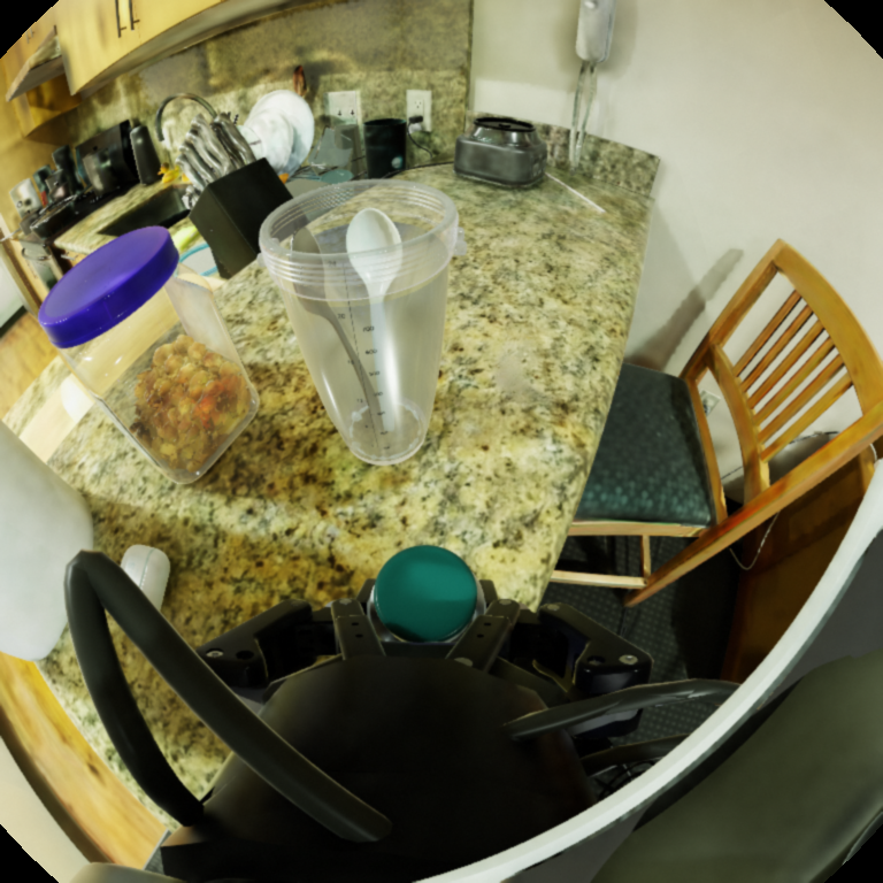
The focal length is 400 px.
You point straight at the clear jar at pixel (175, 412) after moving eighteen centimetres to the left and ten centimetres up.
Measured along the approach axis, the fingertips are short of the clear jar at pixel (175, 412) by four centimetres.
